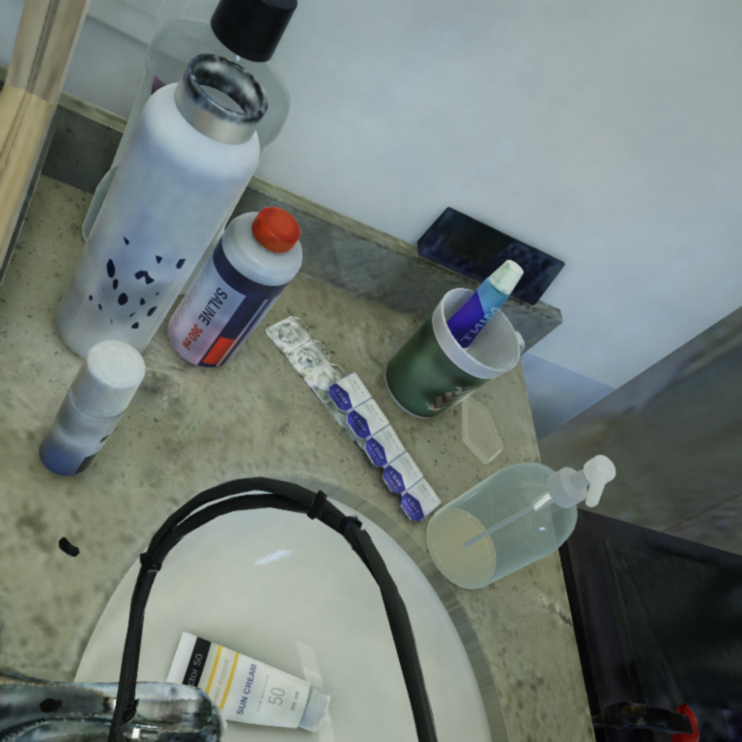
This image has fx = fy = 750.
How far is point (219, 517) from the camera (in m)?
0.630
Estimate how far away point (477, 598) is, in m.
0.653
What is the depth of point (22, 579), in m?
0.462
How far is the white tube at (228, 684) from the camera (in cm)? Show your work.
True size ≈ 11.6 cm
Edges: (173, 662), (302, 714)
Size in pixels = √((302 - 173)² + (714 - 662)²) = 139 px
Depth = focal length · true size / size in pixels = 750 · 11.6 / 139 = 62.6 cm
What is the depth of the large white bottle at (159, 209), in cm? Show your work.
True size ≈ 7.0 cm
Edges: (109, 188), (215, 233)
Size in pixels = √((215 - 109)² + (233 - 188)²) = 115 px
Depth = focal length · true size / size in pixels = 750 · 7.0 / 115 = 45.7 cm
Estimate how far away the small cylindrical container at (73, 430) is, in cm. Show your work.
True size ≈ 3.5 cm
Edges: (52, 420), (102, 446)
Size in pixels = √((102 - 52)² + (446 - 420)²) = 56 px
Depth = focal length · true size / size in pixels = 750 · 3.5 / 56 = 46.9 cm
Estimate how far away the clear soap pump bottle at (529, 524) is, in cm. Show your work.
True size ≈ 7.6 cm
Edges: (501, 468), (545, 556)
Size in pixels = √((545 - 501)² + (556 - 468)²) = 98 px
Depth = focal length · true size / size in pixels = 750 · 7.6 / 98 = 58.2 cm
